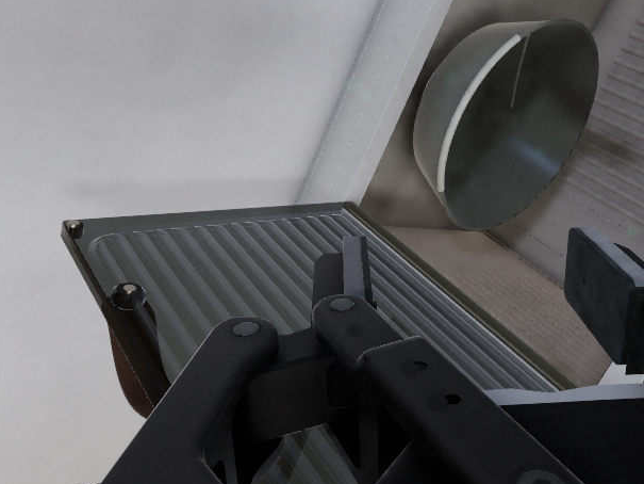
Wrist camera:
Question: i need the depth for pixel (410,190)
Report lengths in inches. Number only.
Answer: 20.7

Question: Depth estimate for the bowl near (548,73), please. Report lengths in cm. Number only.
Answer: 48.2

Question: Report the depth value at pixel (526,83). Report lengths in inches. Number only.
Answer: 19.6

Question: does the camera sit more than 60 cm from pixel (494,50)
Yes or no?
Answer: No.

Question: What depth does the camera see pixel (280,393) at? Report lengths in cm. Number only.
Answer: 11.5

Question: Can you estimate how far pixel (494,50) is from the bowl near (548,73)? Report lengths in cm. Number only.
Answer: 12.7

